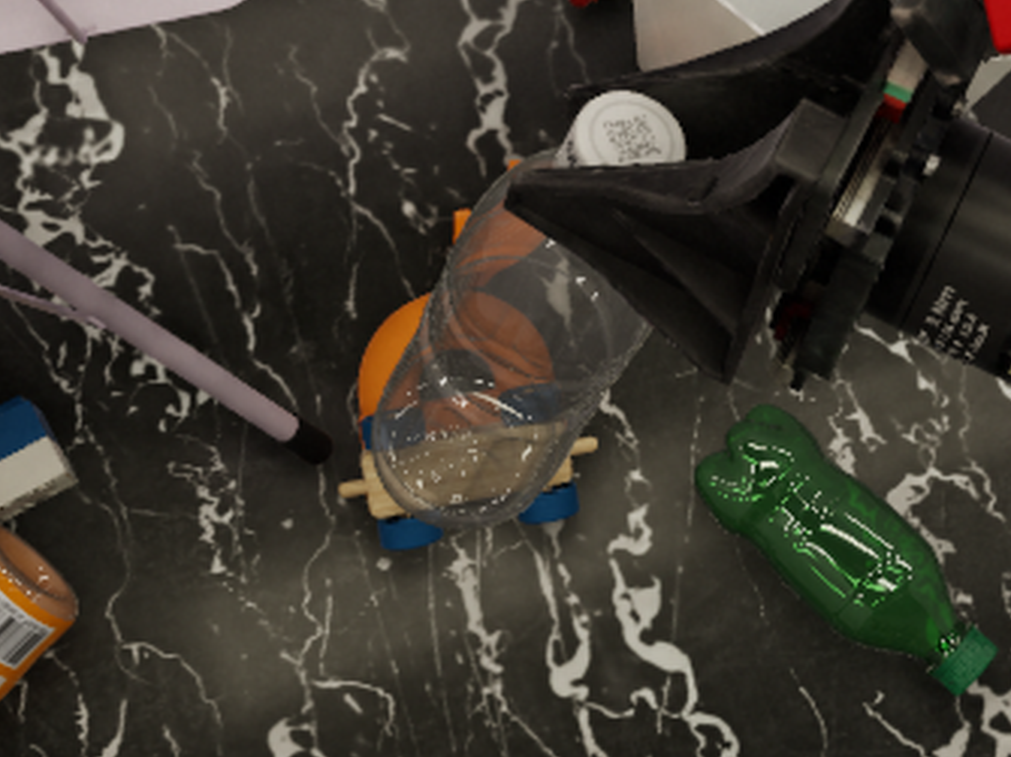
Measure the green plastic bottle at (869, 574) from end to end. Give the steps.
Actual span ≈ 14.7 cm
Opposite edges: (724, 441), (959, 657)
Span in pixels = √((959 − 724)² + (657 − 441)²) = 319 px
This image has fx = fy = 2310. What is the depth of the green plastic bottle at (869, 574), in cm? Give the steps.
Depth = focal length × actual span ÷ span in pixels = 2310 × 14.7 ÷ 319 = 106.4 cm
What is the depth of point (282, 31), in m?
1.157
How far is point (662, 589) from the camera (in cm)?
110.2
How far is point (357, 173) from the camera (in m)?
1.141
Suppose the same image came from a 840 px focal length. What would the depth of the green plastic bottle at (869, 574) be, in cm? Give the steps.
Depth = focal length × actual span ÷ span in pixels = 840 × 14.7 ÷ 319 = 38.7 cm
